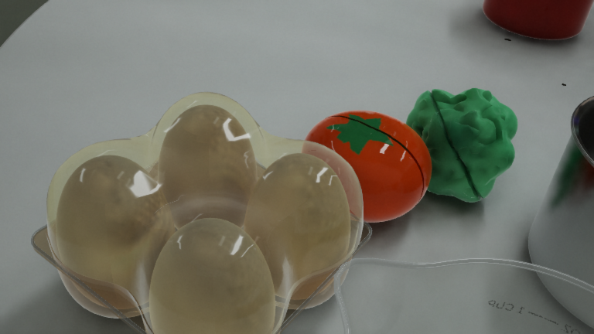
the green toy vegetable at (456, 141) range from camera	0.28 m.
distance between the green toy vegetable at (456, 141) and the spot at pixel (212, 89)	0.16 m.
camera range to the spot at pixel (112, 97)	0.36 m.
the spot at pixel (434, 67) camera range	0.42 m.
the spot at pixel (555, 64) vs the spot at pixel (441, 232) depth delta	0.15 m.
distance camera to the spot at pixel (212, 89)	0.37 m.
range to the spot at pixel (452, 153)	0.29 m.
